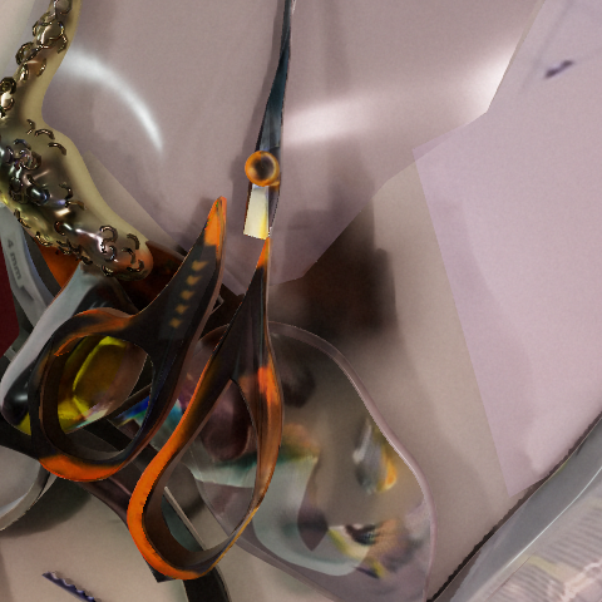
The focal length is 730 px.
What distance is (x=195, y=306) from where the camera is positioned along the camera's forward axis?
21.6cm

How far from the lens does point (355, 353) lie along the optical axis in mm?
255

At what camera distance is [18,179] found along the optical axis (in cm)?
22.7

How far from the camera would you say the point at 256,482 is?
8.49 inches

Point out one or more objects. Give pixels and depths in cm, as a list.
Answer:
- orange scissors [232,354]: 21.7 cm

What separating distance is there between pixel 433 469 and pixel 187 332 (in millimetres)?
106

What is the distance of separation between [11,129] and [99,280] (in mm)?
53

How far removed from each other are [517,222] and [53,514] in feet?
0.657

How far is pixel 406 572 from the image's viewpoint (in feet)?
0.814

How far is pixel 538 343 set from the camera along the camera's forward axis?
0.247 metres

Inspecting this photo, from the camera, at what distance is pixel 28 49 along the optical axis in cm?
23.2

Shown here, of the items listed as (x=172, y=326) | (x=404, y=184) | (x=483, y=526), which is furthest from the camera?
(x=483, y=526)

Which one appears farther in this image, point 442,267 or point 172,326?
point 442,267

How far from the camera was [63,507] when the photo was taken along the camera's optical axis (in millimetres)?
279

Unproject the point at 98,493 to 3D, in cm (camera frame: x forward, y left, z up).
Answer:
(24.8, 6.7, -6.4)

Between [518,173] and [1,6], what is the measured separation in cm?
17.5

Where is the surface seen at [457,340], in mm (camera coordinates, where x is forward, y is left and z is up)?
(250, -54, -14)

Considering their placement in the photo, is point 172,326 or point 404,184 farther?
point 404,184
